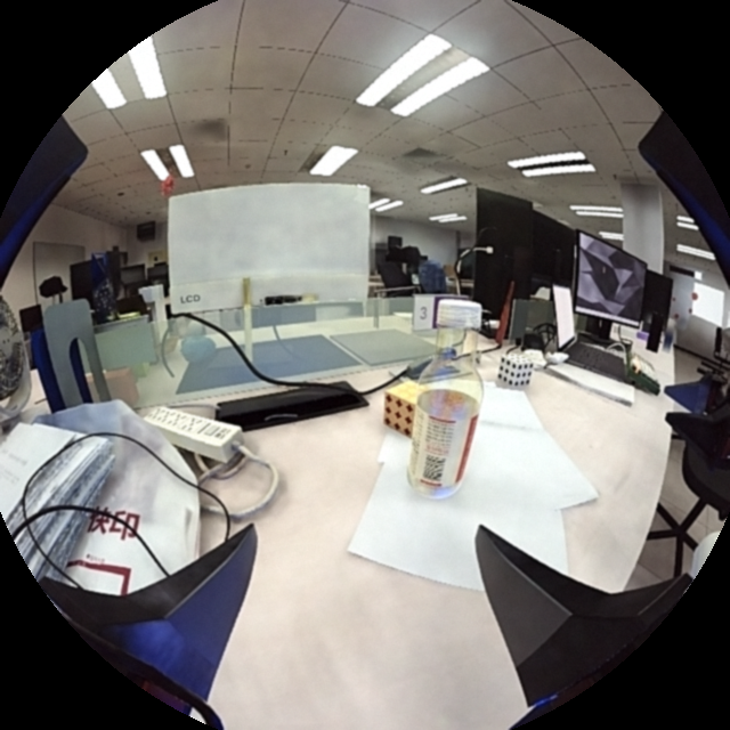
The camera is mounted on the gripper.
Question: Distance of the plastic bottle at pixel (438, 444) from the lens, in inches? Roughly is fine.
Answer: 9 in

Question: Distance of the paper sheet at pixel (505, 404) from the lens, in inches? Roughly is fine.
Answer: 18 in

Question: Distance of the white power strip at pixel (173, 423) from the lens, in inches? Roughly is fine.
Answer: 12 in

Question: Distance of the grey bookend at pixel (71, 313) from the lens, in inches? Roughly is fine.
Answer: 10 in

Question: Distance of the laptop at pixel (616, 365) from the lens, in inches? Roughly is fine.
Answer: 25 in

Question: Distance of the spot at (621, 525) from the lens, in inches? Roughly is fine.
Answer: 7 in

